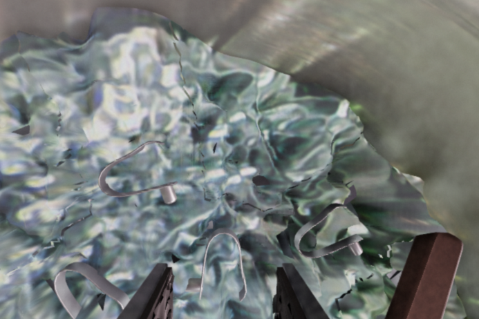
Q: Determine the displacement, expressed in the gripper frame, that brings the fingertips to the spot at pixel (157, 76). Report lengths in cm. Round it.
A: left: 3; up: 9; forward: 2
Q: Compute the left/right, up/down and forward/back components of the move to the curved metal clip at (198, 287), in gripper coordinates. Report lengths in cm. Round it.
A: left: 1; down: 1; forward: 2
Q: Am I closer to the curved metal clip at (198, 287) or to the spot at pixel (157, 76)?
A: curved metal clip at (198, 287)
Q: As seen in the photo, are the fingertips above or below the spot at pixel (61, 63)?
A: below
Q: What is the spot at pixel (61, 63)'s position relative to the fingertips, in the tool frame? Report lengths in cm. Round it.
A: left: 7; up: 9; forward: 2
